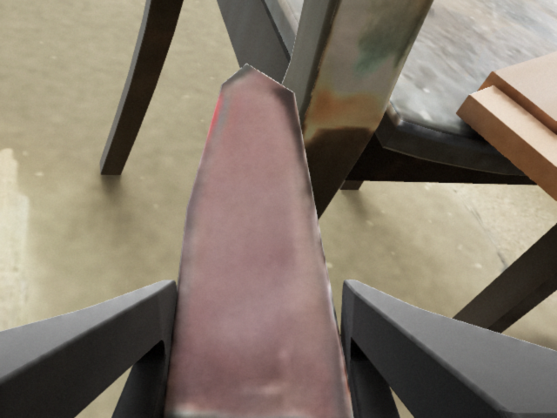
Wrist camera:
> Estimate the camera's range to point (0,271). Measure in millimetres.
Depth: 640 millimetres.
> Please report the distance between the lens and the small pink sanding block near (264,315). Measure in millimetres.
I'd say 111 millimetres.
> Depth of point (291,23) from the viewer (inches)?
That's 10.8 inches.
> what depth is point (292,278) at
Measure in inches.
Close to 4.6 inches.
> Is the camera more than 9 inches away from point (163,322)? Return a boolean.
false
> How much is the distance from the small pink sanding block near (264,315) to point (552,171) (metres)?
Close to 0.174 metres.
